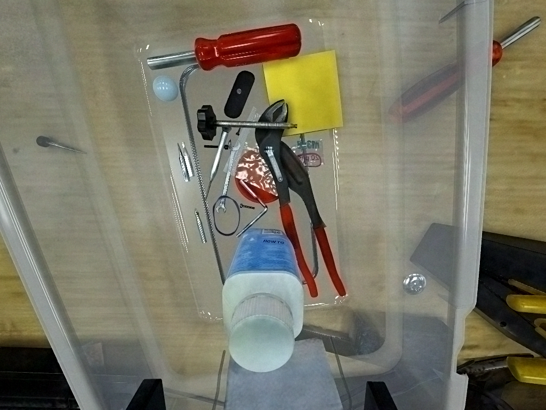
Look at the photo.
The steel hex key at (259, 215) is how far from the camera? [cm] Round it. Answer in JSON. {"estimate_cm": 25}
Is the red nut driver at (273, 48) nearer the camera than the surface at (0, 384), or is it the reverse? Answer in JSON. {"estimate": "red nut driver at (273, 48)"}
If I drew a straight line from the surface at (250, 40) to the steel hex key at (259, 215), how long would it be? [cm] Round it. Answer in JSON. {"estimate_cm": 18}
Has the surface at (323, 353) got more than 50 centimeters of space between it and the camera? Answer in JSON. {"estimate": false}
Depth estimate for the surface at (316, 62), please. [cm] Round it. Answer in JSON. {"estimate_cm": 22}
How far does the camera sit from the surface at (10, 394)? [cm] Round it. Answer in JSON. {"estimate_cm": 24}
Does the surface at (498, 178) appear deeper in the image than the surface at (316, 350)? Answer in JSON. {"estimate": true}
Is the surface at (250, 40) less than 30 centimeters from the camera? Answer in JSON. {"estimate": true}
